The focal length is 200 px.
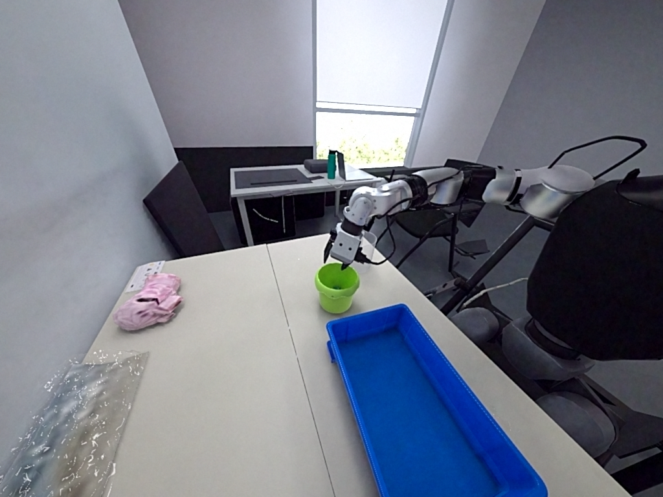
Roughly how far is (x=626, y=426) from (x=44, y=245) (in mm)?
1491

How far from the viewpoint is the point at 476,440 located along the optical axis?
30.6 cm

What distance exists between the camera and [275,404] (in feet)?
1.17

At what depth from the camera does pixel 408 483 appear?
285mm

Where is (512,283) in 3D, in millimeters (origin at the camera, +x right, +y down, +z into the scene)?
(624, 119, 675)

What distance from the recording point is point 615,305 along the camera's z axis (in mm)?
300

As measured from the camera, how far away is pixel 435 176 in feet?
1.26

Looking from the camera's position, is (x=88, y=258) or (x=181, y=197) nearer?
(x=88, y=258)

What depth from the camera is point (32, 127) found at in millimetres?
413

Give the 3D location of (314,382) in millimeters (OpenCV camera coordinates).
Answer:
(-34, 267, 391)

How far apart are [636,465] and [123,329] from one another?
121.6cm

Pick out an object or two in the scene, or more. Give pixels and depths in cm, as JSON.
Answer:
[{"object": "blue tub", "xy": [439, 438], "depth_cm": 32.6}, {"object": "green bucket", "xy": [329, 300], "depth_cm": 49.5}]

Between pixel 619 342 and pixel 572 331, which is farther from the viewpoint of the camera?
pixel 572 331

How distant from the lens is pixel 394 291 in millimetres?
601

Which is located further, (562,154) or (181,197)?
(181,197)

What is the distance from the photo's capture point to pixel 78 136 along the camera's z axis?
1.739 feet

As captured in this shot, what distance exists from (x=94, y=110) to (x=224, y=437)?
98.0 centimetres

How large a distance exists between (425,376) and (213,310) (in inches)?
20.78
